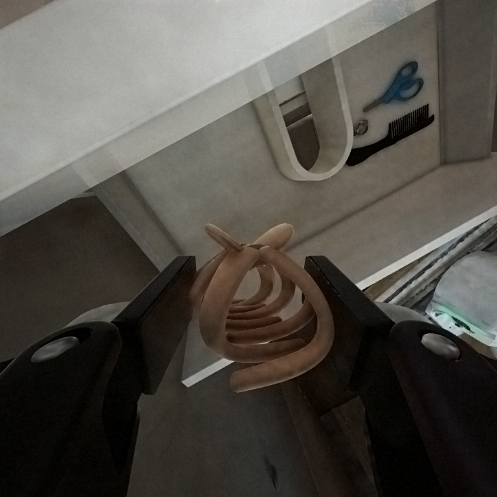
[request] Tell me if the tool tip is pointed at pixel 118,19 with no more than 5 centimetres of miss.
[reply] no
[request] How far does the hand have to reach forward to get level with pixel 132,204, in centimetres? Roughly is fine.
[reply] 25 centimetres
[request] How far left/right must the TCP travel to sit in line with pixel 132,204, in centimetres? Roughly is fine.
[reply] 20 centimetres left
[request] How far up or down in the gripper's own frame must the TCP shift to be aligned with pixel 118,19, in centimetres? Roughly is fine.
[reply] 10 centimetres up
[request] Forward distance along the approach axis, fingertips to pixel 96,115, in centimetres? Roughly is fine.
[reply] 4 centimetres
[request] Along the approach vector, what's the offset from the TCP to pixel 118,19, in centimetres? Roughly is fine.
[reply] 5 centimetres
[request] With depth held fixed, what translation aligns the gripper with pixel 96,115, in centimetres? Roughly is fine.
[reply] 8 centimetres left / 7 centimetres up
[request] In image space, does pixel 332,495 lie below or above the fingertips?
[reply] below
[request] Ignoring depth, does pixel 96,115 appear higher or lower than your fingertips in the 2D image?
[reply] higher
